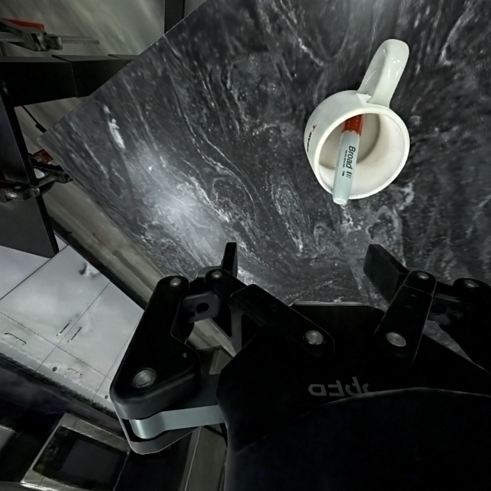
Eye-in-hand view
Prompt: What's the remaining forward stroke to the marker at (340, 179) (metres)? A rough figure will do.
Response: Approximately 0.10 metres.

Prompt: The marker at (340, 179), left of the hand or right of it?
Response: Right for the marker at (340, 179).

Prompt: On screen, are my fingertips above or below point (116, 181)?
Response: In the photo, the fingertips are below point (116, 181).

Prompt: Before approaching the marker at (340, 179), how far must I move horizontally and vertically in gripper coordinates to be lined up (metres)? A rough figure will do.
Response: Go 0.06 metres right and 0.03 metres up.

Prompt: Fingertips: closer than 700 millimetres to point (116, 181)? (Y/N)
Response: Y

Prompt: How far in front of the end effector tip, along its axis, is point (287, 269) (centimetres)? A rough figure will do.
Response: Around 25 centimetres forward.

